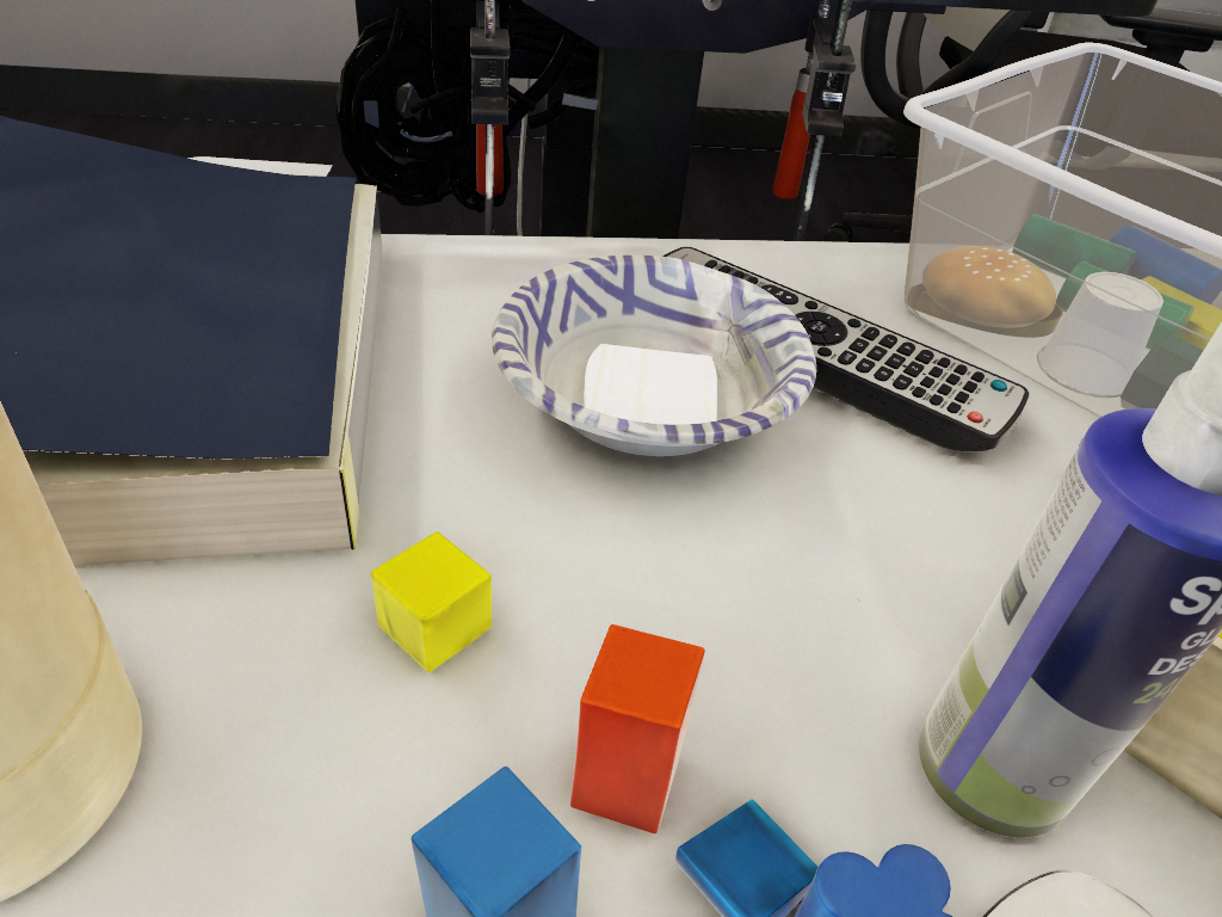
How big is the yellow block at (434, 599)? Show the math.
Actual size ≈ 4.2 cm
Opposite edges: (401, 552), (467, 645)
Size in pixels = √((467 - 401)² + (645 - 552)²) = 114 px
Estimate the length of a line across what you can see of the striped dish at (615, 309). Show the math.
Actual size ≈ 14.6 cm
Opposite edges: (494, 355), (815, 355)
Size in pixels = 815 - 494 = 321 px
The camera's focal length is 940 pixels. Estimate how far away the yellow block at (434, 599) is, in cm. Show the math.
Distance from the camera = focal length · actual size / size in pixels = 940 · 4.2 / 114 = 34.6 cm
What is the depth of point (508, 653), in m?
0.340
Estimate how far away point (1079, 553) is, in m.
0.233
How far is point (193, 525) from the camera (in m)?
0.351
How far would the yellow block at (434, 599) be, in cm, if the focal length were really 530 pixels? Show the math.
Distance from the camera = focal length · actual size / size in pixels = 530 · 4.2 / 114 = 19.5 cm
